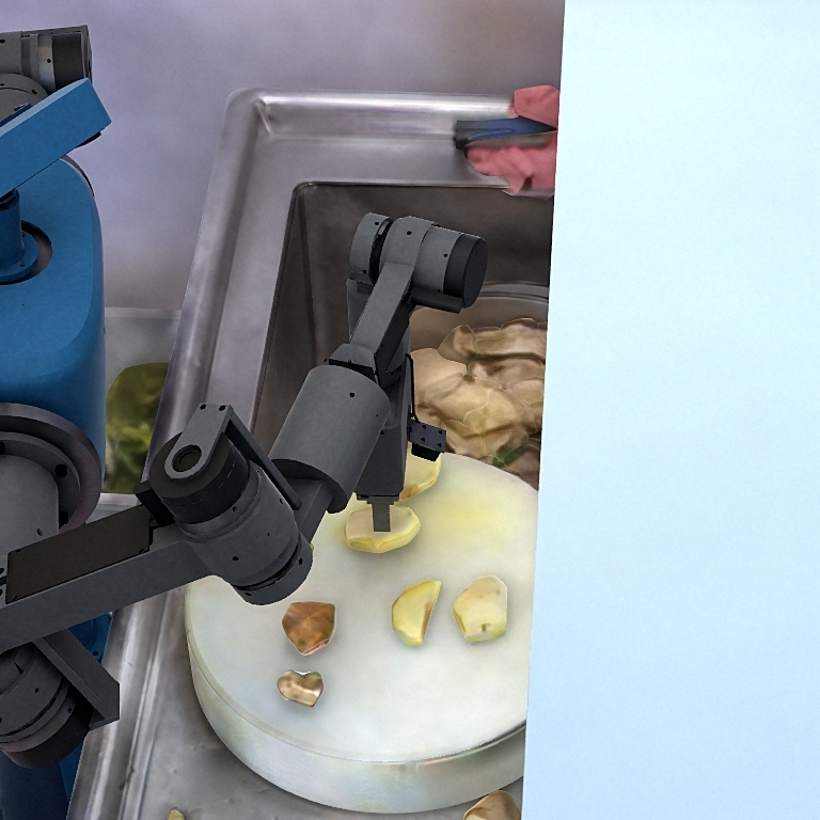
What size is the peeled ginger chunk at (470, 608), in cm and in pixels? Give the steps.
Actual span ≈ 4.9 cm
Edges: (451, 608), (507, 608)
Span in pixels = 507 - 451 = 56 px
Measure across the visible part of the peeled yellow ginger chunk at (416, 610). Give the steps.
Actual span ≈ 3.6 cm
Edges: (393, 603), (431, 615)
Span in pixels = sqrt((431 - 393)^2 + (615 - 603)^2) = 40 px
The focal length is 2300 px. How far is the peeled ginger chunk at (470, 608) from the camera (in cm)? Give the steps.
Distance = focal length * actual span / span in pixels = 2300 * 4.9 / 56 = 201.2 cm
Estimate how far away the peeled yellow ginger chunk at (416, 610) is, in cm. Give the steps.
Distance = focal length * actual span / span in pixels = 2300 * 3.6 / 40 = 207.0 cm
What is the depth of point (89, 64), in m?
2.36
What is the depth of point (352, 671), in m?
2.03
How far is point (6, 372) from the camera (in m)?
1.90
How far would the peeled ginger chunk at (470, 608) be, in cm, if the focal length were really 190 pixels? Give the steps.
Distance = focal length * actual span / span in pixels = 190 * 4.9 / 56 = 16.6 cm
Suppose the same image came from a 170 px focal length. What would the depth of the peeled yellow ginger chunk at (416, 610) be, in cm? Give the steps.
Distance = focal length * actual span / span in pixels = 170 * 3.6 / 40 = 15.3 cm
